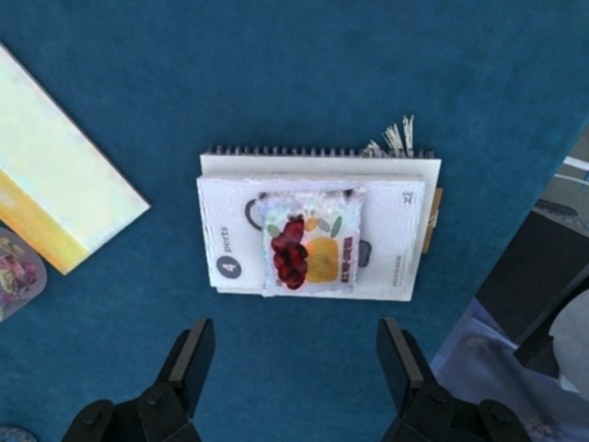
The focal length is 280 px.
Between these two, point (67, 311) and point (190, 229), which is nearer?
point (190, 229)

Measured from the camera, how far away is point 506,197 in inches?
10.35

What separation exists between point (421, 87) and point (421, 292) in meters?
0.207

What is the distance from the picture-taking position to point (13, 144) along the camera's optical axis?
0.872ft

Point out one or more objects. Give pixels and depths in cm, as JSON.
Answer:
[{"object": "white wrapped snack packet", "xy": [306, 228], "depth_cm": 22.5}]

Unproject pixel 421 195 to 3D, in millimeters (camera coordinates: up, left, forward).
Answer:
(21, -105, 229)

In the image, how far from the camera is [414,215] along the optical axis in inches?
9.30

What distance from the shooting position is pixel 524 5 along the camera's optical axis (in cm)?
20.7

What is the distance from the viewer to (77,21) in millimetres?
228

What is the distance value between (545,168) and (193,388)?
1.054 ft

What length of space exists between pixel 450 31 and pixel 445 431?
0.259 meters

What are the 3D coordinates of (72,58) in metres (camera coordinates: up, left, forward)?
(0.139, 0.190, 0.239)

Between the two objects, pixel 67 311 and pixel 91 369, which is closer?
pixel 67 311

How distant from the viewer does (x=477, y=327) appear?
1.664 ft

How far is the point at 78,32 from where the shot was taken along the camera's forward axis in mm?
231

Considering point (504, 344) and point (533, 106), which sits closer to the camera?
point (533, 106)

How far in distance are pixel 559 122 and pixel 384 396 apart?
363 millimetres

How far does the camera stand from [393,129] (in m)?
0.246
